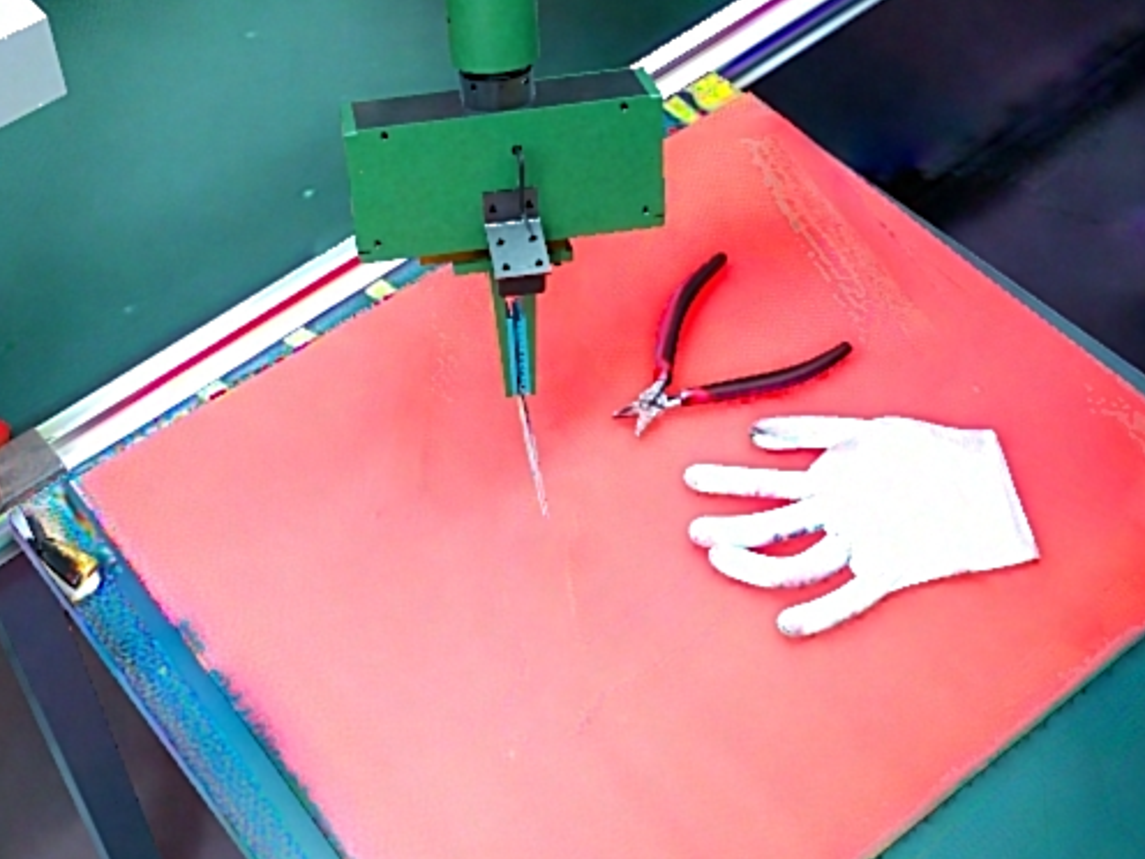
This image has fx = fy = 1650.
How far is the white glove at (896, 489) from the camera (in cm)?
94.7
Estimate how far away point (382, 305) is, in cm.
102.1
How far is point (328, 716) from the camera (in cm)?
84.2
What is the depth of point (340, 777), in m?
0.821
